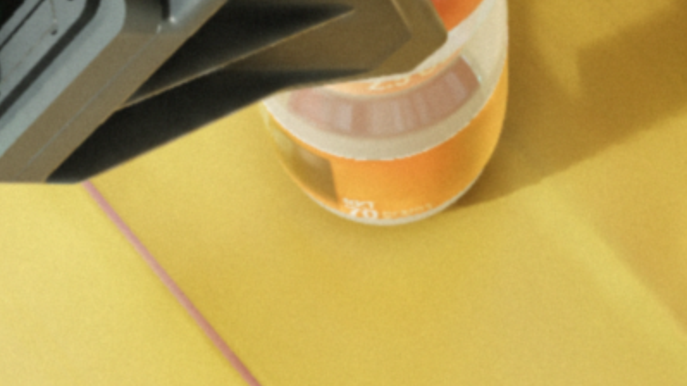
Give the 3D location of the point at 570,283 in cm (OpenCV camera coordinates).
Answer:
(5.0, 2.0, 43.3)

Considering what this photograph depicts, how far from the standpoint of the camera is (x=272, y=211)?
1.449ft

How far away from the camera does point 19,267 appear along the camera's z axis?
439mm

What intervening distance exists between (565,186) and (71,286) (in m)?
0.113

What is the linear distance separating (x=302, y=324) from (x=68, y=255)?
55 millimetres

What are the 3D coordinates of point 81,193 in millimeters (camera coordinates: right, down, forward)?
(-59, 0, 445)

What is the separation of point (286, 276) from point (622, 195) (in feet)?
0.253

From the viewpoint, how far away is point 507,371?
1.400 ft

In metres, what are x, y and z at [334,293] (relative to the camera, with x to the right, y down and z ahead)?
(-0.002, 0.022, 0.434)

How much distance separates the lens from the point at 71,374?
0.430m

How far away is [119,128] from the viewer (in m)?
0.285

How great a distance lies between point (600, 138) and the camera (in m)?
0.445

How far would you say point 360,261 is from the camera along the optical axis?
0.437m

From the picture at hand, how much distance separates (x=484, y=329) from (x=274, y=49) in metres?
0.148

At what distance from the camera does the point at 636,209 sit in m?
0.439

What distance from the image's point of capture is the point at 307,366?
42.9 centimetres

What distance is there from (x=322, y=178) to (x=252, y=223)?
0.142 ft
